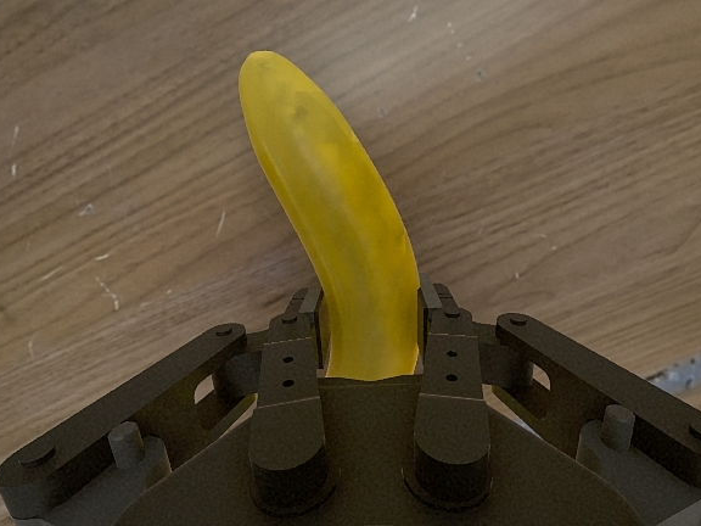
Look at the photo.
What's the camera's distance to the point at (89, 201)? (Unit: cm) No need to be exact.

19 cm

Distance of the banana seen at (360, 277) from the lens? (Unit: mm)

124 mm

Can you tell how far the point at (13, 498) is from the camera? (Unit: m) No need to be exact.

0.07 m

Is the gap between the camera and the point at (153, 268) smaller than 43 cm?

yes

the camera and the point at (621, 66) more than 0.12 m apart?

yes

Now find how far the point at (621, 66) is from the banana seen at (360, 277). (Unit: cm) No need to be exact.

15 cm

